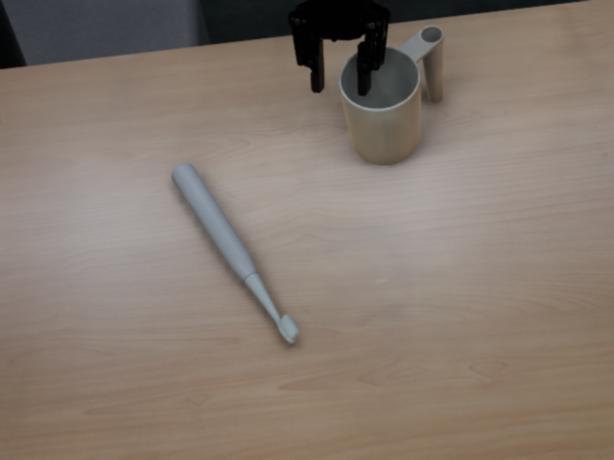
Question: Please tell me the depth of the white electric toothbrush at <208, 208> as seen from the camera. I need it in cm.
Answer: Estimated at 164 centimetres.

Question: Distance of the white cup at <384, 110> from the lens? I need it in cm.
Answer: Maybe 159 centimetres.

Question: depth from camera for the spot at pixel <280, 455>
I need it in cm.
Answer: It's roughly 152 centimetres from the lens.

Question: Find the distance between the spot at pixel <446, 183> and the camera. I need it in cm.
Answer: It's about 166 centimetres away.

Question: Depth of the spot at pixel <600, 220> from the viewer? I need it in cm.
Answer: That's 161 centimetres.

